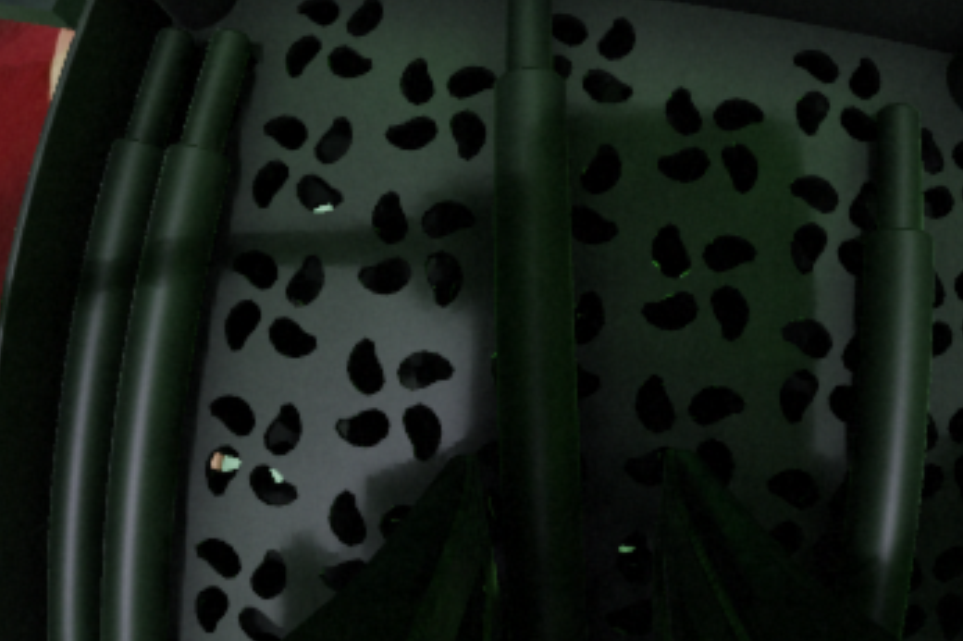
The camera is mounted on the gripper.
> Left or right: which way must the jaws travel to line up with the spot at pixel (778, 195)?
Right
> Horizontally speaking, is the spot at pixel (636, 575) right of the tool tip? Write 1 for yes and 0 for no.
1
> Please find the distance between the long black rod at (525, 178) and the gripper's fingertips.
4.5 centimeters
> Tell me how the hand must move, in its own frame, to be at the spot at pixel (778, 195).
3.7 centimeters to the right, 2.7 centimeters up, 3.8 centimeters forward
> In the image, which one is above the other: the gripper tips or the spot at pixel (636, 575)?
The gripper tips
